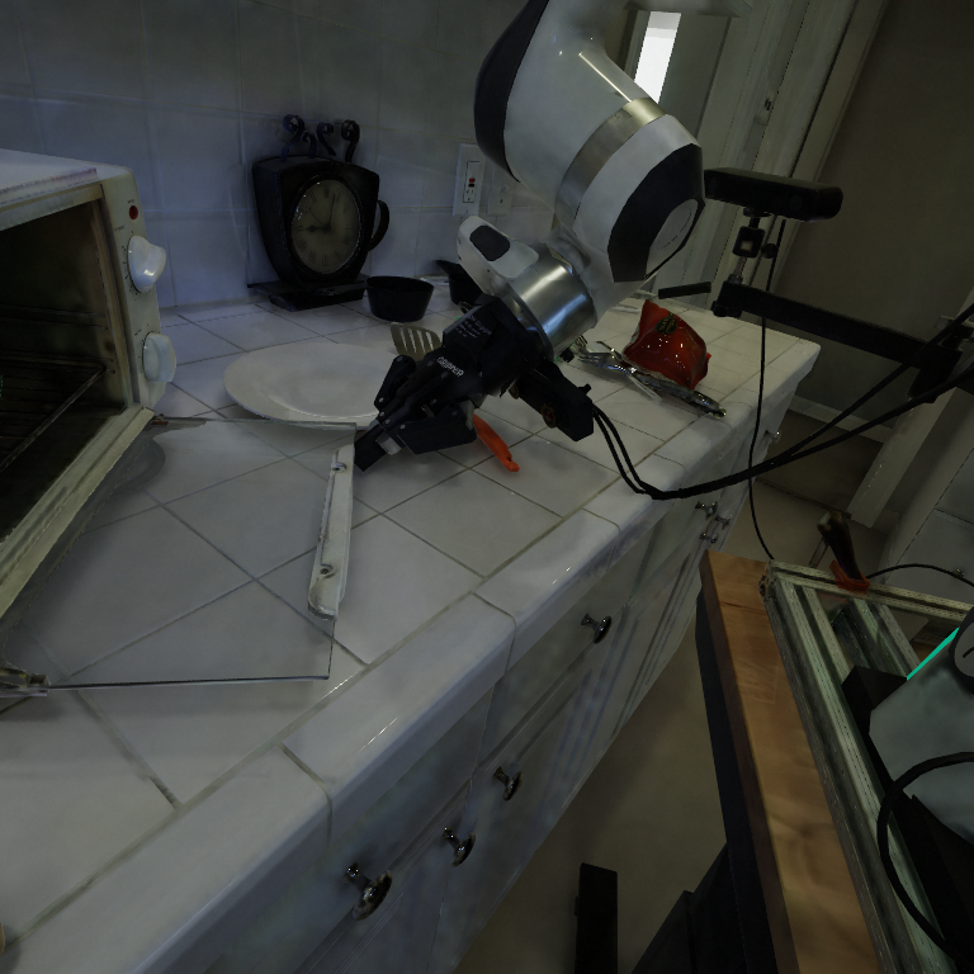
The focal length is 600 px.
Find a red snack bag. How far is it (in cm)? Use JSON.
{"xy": [679, 354], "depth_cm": 78.9}
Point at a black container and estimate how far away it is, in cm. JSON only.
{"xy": [415, 293], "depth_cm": 84.3}
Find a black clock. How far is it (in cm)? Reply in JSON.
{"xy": [325, 237], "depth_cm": 82.9}
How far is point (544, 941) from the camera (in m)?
1.042
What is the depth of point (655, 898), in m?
1.129
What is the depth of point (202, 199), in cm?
73.7
